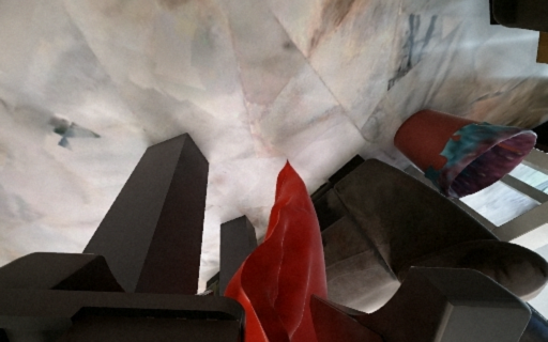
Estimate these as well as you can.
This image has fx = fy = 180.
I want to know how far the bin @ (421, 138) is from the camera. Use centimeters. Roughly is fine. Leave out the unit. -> 68
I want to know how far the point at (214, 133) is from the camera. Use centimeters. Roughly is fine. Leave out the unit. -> 60
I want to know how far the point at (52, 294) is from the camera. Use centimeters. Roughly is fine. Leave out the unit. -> 3
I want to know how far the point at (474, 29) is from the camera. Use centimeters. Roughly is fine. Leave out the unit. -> 58
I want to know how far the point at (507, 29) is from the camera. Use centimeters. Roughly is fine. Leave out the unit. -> 61
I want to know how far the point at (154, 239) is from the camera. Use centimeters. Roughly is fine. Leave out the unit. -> 29
